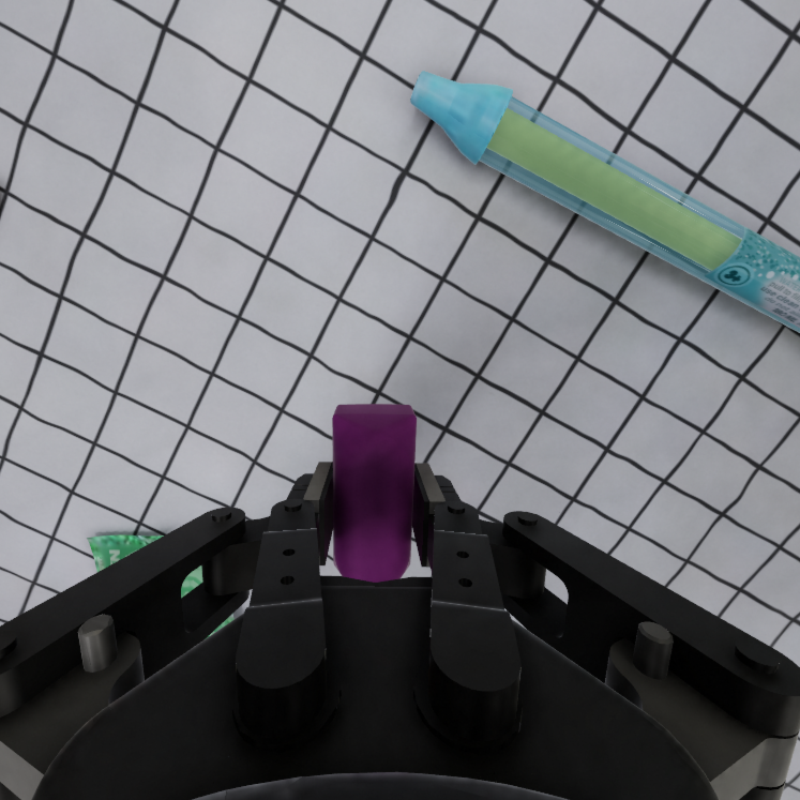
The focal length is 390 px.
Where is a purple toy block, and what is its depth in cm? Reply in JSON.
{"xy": [381, 502], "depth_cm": 12.7}
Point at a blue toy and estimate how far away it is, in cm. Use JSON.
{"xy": [584, 180], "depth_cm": 18.8}
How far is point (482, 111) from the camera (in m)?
0.180
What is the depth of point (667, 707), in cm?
6.1
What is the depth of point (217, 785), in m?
0.045
